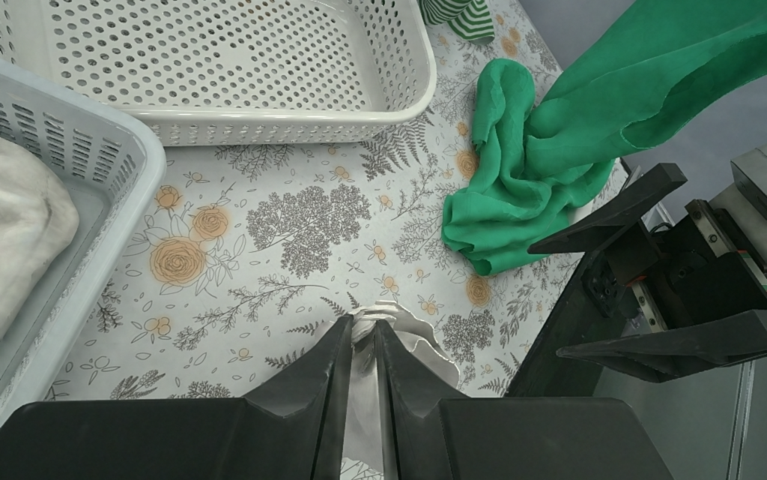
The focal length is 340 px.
gripper pushed 20 centimetres where it points... still short of the green shirt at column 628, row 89?
yes
Say whether the arm needs to shift left or right to align with the green shirt.
right
The rectangular basket at column 58, row 319, left or right of the fingertips, and how much?
left by 14.6 centimetres
I'd like the distance from the camera to the white oval basket at column 29, row 48.
26.1 centimetres
Checking alignment with the white oval basket at column 29, row 48: does the arm go left or right?
left
